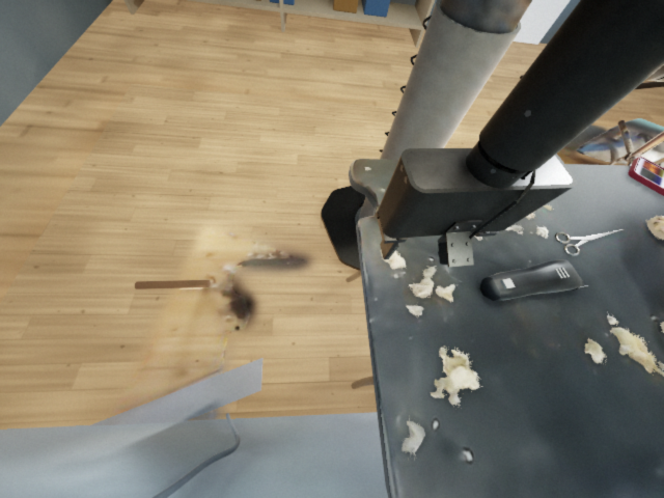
Relative to the camera, the black hair clipper sits at a depth of thirty-six centimetres.
The estimated width of the black hair clipper is four centimetres.
The range from the camera to the smartphone is fifty-three centimetres.
The distance from the camera to the silver grooming scissors is forty-four centimetres.
